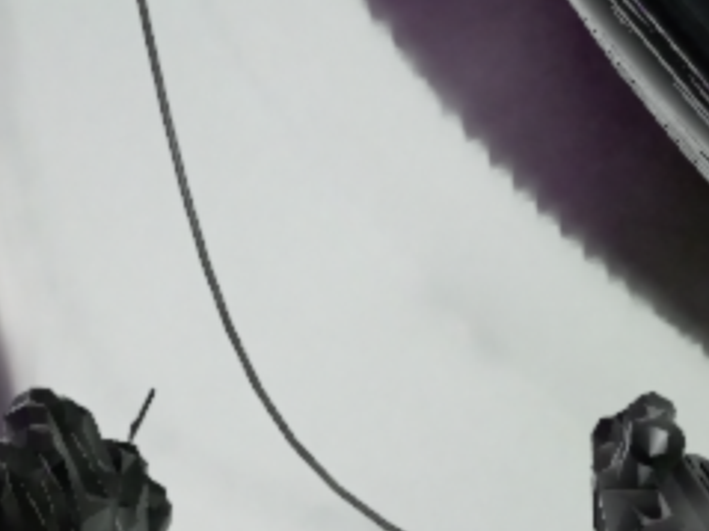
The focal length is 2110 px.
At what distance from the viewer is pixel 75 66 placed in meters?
0.280

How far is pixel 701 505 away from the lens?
0.070 meters

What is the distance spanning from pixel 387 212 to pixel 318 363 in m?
0.022

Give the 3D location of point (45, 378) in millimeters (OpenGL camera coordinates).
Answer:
(-40, -15, -281)

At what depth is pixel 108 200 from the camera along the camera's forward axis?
280mm

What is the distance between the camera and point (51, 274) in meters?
0.281

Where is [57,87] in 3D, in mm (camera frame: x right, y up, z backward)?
(-39, 23, -281)

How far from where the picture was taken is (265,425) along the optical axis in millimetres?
278

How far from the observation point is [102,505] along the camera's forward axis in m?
0.075

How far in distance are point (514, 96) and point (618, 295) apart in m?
0.029

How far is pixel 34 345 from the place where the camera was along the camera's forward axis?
0.281 meters

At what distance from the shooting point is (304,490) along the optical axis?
0.277 meters

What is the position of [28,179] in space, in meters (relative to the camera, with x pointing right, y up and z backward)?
(-0.043, 0.011, -0.281)

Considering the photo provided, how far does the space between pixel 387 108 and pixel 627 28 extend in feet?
0.233

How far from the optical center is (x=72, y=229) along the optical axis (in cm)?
28.1
